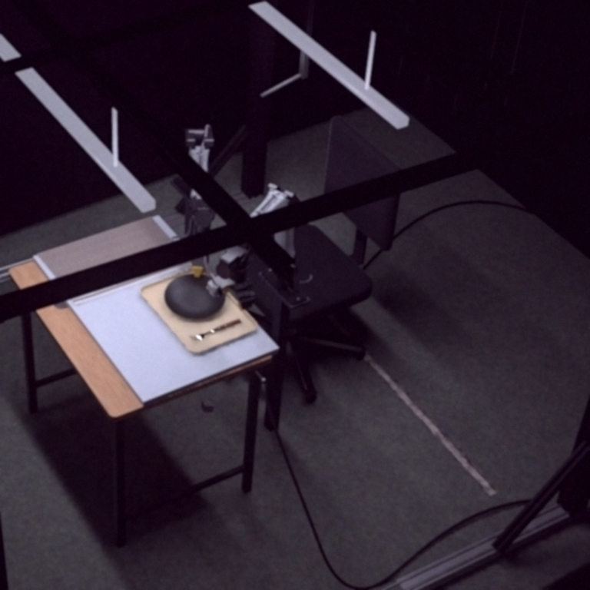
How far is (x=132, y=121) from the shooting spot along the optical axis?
10.952 feet

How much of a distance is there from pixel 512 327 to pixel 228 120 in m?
1.68

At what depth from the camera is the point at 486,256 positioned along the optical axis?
5.97 m

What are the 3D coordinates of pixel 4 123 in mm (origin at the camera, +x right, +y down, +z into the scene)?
(-1192, -704, 5434)

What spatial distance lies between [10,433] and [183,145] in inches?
70.43

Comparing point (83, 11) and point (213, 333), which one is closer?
point (213, 333)

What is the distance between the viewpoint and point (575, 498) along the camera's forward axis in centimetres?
473.3

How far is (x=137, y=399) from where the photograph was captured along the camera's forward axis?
4178 millimetres

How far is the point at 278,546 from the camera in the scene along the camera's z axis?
4644 mm

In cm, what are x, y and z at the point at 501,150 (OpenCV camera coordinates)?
(51.6, -36.1, 331.9)

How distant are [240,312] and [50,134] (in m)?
1.58

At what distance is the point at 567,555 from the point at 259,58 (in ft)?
7.88

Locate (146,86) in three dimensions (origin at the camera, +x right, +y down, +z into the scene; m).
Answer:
(-0.649, -0.910, 5.787)

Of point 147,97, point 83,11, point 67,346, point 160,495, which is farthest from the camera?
point 147,97

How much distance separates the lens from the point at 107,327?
4388mm

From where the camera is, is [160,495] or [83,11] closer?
[160,495]

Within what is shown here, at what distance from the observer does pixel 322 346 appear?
17.841 feet

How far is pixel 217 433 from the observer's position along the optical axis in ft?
16.50

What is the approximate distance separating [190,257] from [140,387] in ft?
4.34

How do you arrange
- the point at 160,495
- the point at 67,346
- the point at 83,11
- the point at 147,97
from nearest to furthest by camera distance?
the point at 67,346 → the point at 160,495 → the point at 83,11 → the point at 147,97

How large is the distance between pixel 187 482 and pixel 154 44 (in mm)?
1952

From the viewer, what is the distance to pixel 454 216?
6.18 meters

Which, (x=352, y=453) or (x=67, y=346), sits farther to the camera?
(x=352, y=453)
